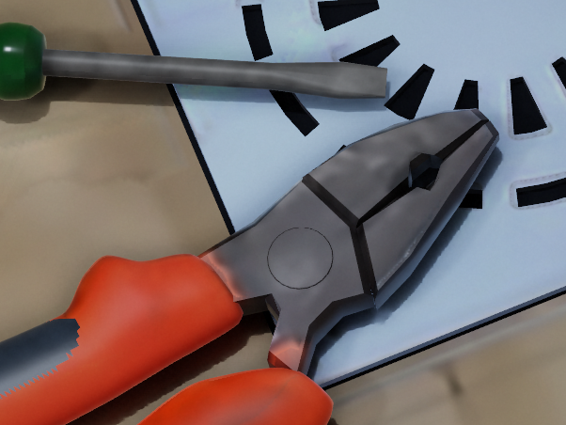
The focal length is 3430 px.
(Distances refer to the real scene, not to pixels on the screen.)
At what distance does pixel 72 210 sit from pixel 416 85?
83 mm

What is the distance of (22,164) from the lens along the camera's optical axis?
782 millimetres

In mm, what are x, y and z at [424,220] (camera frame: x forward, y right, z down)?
(754, 31, 2)

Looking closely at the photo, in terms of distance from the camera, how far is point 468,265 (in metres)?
0.762

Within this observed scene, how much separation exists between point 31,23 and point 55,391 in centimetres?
9.8

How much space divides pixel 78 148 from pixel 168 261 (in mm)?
44

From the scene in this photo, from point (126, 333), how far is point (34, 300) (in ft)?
0.109

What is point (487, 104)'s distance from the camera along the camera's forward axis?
0.776m

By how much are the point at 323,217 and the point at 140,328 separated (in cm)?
4.8

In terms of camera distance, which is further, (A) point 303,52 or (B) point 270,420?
(A) point 303,52

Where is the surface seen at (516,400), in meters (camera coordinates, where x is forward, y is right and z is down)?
(0.753, 0.051, 0.041)

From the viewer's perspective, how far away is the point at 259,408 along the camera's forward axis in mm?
737

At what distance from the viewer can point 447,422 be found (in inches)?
29.62

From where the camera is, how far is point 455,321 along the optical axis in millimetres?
758

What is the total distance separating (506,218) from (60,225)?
10.1cm

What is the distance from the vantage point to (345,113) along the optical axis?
778 mm

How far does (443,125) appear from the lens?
0.763 metres

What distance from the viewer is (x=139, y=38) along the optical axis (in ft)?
2.597

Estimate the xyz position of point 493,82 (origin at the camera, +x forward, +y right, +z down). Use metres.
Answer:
(0.778, 0.048, -0.030)
